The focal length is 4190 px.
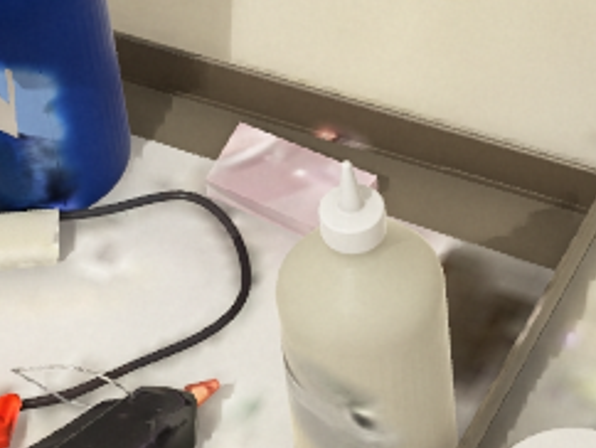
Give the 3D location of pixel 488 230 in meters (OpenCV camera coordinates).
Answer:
(0.096, 0.003, 2.120)

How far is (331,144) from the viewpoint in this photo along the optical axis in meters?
2.167

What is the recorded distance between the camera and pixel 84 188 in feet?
7.006

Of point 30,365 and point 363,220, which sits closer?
point 363,220

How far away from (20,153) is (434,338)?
28.0 cm

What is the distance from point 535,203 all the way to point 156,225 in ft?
0.634

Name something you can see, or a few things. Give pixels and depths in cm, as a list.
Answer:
- squeeze bottle (353,370): 192.3 cm
- cream rectangular bar (3,232): 211.8 cm

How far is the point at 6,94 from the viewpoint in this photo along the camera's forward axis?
2072 millimetres

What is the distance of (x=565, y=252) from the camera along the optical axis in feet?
6.909

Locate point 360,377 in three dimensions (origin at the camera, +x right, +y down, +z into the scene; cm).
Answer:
(2.9, 7.1, 192.7)

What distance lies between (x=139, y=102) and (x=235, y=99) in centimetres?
5.2

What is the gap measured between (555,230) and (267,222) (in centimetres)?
14.6

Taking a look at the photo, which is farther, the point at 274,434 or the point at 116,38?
the point at 116,38

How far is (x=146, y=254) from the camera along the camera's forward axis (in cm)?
212.5

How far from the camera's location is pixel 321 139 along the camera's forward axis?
2.170 metres

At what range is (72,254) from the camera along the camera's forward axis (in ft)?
6.986

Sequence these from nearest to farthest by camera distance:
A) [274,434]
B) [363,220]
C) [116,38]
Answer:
[363,220] < [274,434] < [116,38]

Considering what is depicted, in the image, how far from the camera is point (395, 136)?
2.148m
